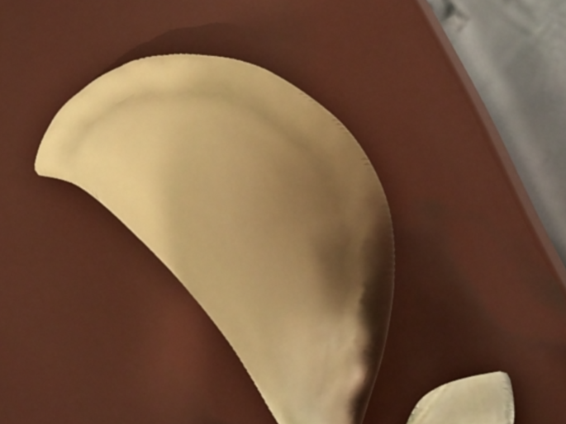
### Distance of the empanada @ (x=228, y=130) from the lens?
0.306 m

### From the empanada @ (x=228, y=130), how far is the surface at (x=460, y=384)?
0.069 m

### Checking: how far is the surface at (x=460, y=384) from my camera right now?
0.289 m

